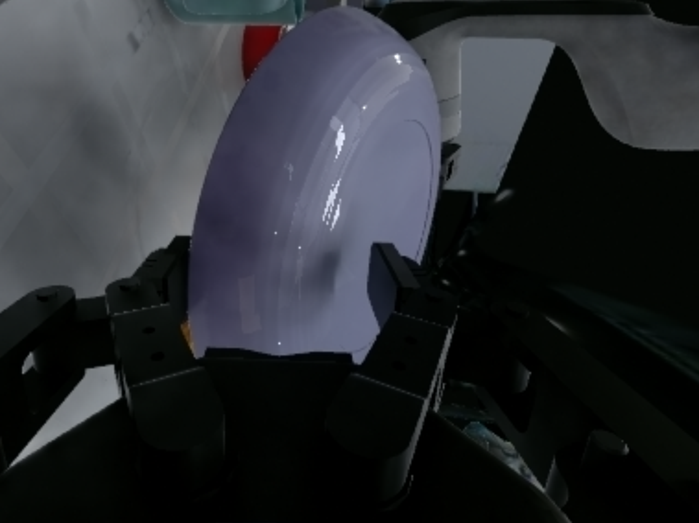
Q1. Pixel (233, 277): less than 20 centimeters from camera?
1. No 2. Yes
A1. 2

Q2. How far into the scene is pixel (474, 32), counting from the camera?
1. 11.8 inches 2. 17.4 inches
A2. 2

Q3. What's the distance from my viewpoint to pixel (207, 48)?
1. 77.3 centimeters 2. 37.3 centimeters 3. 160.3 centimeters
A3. 2

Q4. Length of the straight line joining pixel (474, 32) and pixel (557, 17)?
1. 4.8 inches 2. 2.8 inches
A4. 2

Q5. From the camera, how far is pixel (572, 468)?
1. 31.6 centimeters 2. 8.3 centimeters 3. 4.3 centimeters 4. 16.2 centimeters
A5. 2

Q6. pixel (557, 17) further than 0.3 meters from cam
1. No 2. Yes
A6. 2

